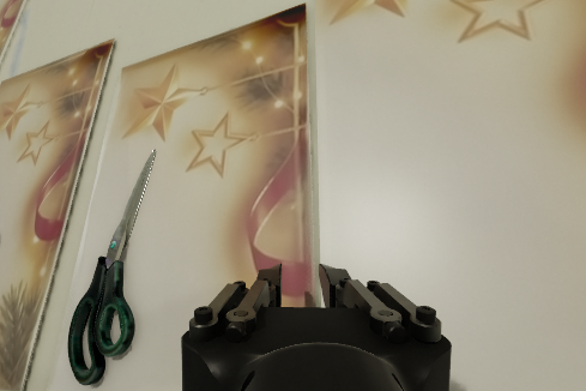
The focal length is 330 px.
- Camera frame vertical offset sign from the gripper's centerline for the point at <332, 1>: up
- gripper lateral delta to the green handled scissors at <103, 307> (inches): left by 7
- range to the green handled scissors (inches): 13
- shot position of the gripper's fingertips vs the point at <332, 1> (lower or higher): lower
